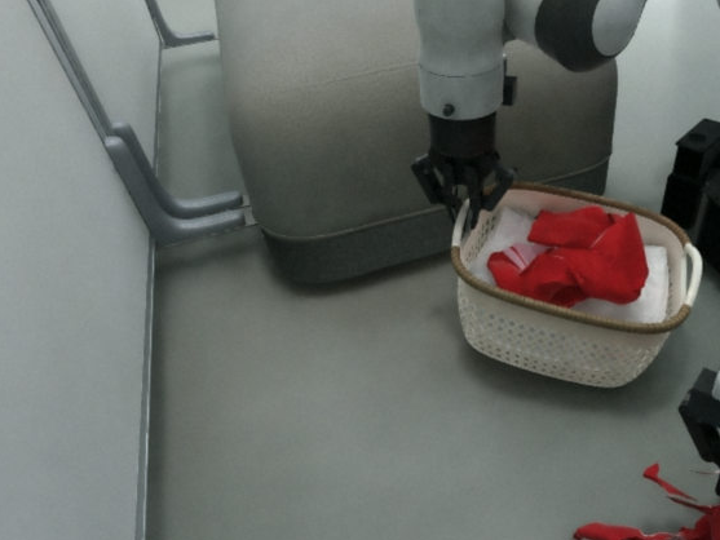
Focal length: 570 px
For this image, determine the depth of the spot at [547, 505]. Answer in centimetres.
59.8 centimetres
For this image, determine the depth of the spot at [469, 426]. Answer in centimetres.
69.6 centimetres
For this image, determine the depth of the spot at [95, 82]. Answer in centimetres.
96.2 centimetres
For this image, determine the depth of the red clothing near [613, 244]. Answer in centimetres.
59.8 centimetres
